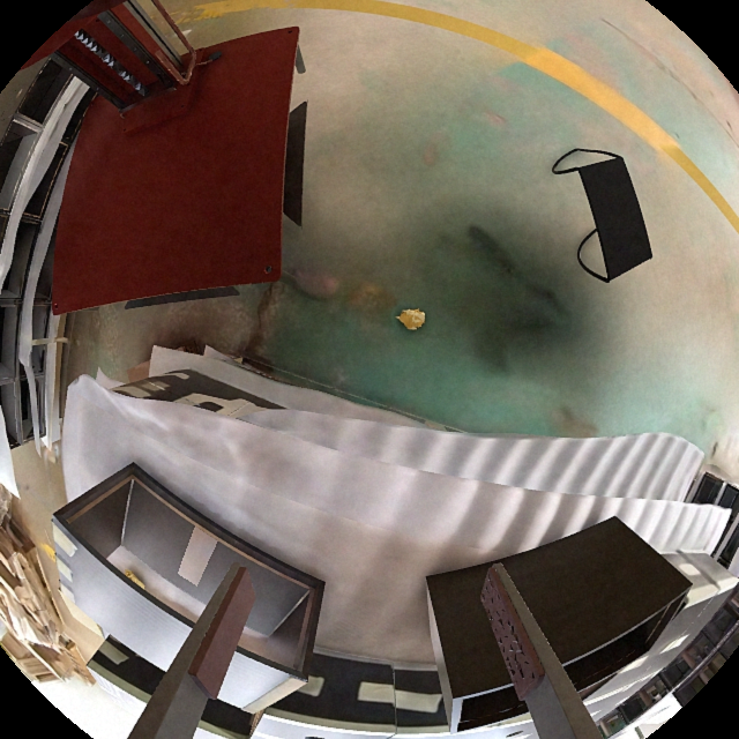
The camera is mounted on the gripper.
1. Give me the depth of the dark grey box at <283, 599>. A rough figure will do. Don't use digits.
twenty-five centimetres
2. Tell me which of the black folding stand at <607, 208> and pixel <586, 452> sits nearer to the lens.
pixel <586, 452>
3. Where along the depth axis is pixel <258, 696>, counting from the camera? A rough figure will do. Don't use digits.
fifteen centimetres
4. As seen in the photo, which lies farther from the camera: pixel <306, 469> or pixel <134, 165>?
pixel <134, 165>
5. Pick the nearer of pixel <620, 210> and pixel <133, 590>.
pixel <133, 590>
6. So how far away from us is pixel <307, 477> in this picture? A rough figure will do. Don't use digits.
twenty-three centimetres
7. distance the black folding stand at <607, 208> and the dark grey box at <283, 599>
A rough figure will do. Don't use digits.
eighty centimetres
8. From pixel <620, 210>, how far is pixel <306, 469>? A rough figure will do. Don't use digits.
seventy-two centimetres
